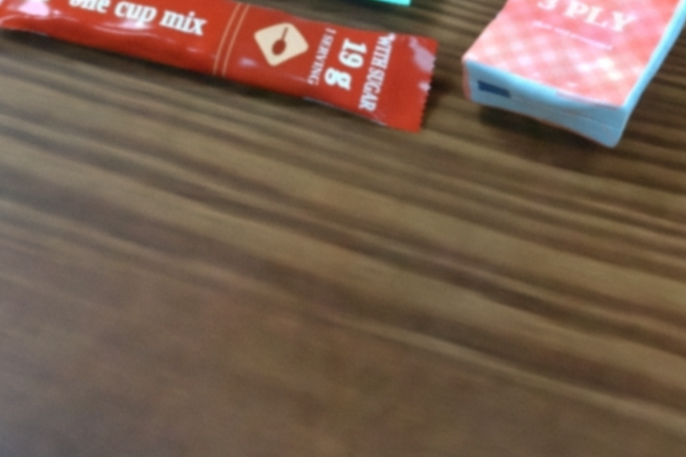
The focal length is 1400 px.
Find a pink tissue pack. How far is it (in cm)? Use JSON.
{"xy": [567, 68], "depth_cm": 42.2}
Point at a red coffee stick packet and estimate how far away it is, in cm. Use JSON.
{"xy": [298, 56], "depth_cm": 45.0}
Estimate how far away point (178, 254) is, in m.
0.41
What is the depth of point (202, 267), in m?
0.41
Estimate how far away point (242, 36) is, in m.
0.45
